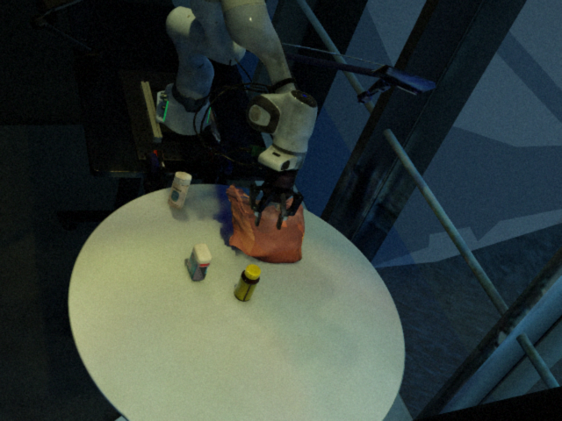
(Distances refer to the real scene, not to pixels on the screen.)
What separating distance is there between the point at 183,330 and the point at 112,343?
0.586 feet

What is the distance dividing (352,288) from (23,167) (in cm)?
202.0

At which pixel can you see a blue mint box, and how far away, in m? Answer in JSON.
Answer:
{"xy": [198, 252], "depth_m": 1.912}

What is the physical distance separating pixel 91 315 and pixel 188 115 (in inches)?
32.10

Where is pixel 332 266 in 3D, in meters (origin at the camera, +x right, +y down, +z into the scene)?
(0.149, 0.162, 2.161)

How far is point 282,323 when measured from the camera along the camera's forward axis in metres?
1.96

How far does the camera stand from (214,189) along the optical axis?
7.313 ft

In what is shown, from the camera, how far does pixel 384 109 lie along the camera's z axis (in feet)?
9.45

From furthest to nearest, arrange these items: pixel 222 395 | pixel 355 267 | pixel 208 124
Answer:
pixel 208 124, pixel 355 267, pixel 222 395

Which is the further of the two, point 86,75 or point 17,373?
point 17,373

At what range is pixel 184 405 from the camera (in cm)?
170.8

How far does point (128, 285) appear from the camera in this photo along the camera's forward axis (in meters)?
1.89

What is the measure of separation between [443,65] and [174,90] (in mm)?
1074

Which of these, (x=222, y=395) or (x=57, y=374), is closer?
(x=222, y=395)

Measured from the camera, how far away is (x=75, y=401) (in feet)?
9.09

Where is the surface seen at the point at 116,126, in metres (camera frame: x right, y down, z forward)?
(-0.534, -0.272, 2.411)

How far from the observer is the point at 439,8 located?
8.467 feet

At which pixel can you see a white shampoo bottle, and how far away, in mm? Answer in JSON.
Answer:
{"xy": [179, 199], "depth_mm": 2098}

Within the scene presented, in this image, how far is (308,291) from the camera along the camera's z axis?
2.06 meters
